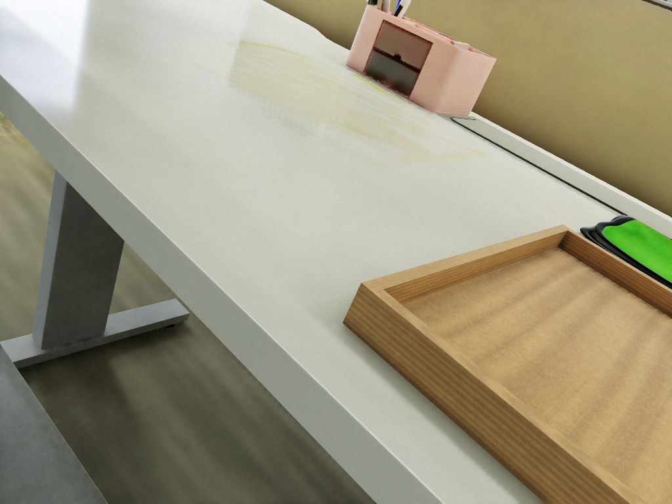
Next: the spot at x=624, y=480 or the pink desk organizer at x=442, y=64, which is closer to the camera?
the spot at x=624, y=480
i need the depth for the flat rectangular panel at x=442, y=116
84.7 cm
Find the distance between the wooden tray wall at x=499, y=252 and the camera.
36.9 cm
How far does the camera sit from the spot at x=485, y=492?
21.2 cm
How far back is the spot at x=183, y=321 relative to the spot at x=82, y=151, as seen by the camera?
119.9 cm
need distance the pink desk organizer at x=442, y=64 to the wooden tray wall at x=499, y=252
53.6 cm
What is the distance between the camera and the spot at x=478, y=425?
23.3 cm
